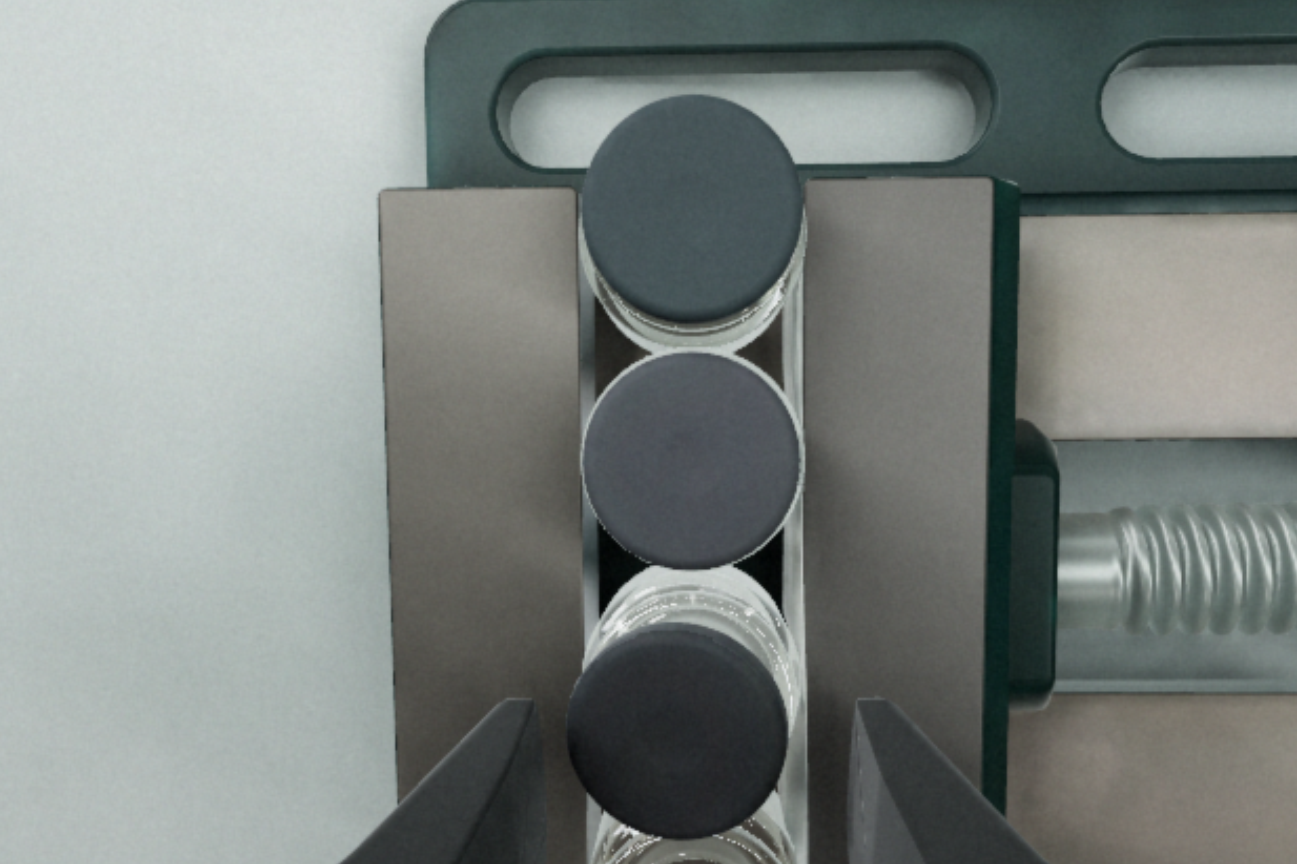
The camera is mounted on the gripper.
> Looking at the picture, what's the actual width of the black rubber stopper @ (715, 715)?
1.9 cm
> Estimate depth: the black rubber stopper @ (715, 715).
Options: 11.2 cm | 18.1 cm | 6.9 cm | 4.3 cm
11.2 cm
